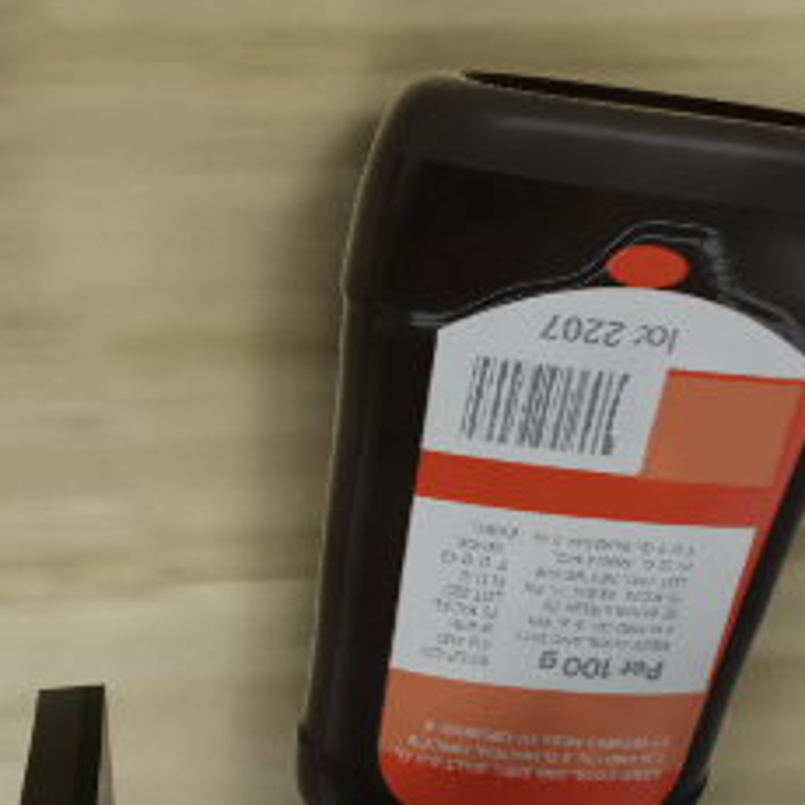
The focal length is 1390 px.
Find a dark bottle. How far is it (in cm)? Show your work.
Position in the image: (477, 691)
Opposite edges: (329, 462), (794, 539)
Apparent span = √((794 − 329)² + (539 − 462)²) = 471 px
Real span ≈ 7.2 cm
Distance from the camera = focal length × real span / apparent span = 1390 × 7.2 / 471 = 21.2 cm
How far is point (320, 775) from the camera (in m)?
0.226
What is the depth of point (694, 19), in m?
0.206
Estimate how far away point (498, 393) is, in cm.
19.6
